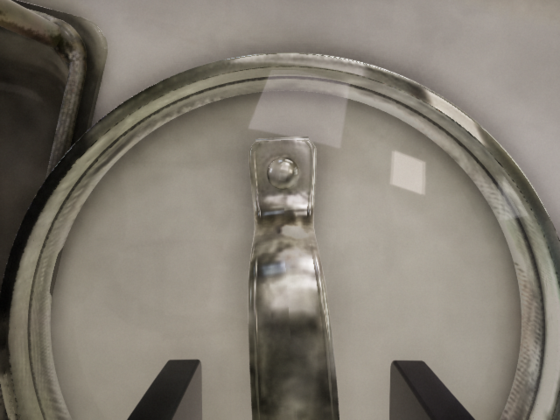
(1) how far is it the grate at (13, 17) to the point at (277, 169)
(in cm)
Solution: approx. 7.5 centimetres
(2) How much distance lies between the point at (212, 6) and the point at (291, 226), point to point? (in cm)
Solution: approx. 7.5 centimetres
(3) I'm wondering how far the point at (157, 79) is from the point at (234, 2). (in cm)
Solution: approx. 3.4 centimetres
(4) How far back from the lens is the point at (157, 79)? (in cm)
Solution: approx. 10.5 centimetres
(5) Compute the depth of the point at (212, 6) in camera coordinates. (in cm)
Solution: approx. 10.2 centimetres
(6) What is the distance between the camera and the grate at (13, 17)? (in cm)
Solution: approx. 8.0 centimetres
